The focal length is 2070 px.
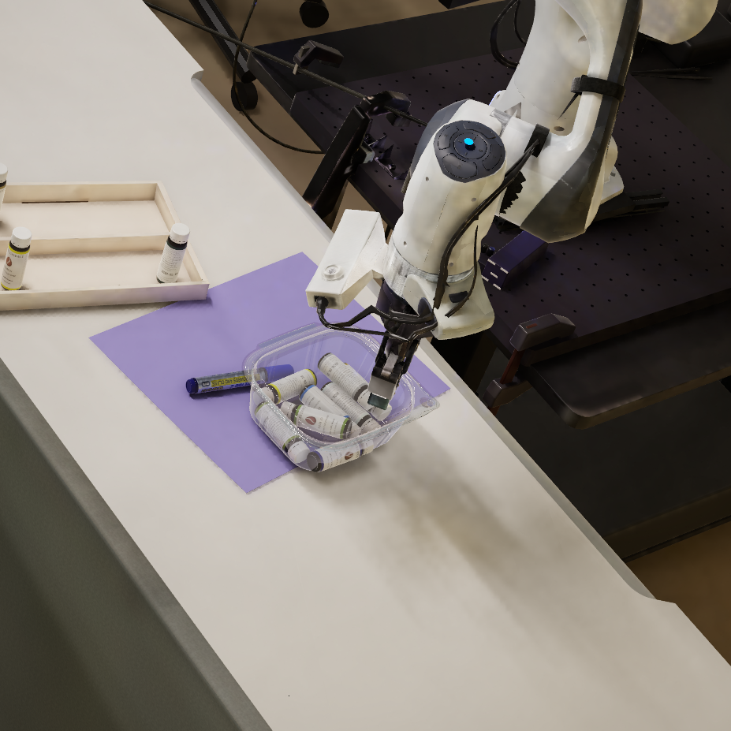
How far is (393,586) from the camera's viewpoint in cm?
212.5

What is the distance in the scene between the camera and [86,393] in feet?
7.21

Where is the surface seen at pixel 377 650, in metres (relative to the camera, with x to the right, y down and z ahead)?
(0.012, 0.284, 2.055)

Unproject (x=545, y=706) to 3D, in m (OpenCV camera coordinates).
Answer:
(0.180, 0.341, 2.067)

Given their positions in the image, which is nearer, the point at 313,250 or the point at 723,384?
the point at 313,250

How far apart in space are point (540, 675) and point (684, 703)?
0.16 meters

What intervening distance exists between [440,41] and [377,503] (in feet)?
2.89

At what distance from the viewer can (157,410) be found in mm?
2210

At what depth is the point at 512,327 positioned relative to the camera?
95.29 inches

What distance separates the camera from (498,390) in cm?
242.8

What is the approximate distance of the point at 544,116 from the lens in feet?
8.10

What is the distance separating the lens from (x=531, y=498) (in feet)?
7.48

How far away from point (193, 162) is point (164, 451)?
1.654 feet

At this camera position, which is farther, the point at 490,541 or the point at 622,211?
the point at 622,211

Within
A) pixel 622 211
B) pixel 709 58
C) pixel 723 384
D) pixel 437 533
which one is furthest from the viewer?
pixel 723 384

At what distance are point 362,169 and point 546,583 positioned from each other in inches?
24.92

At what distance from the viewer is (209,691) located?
1.45m
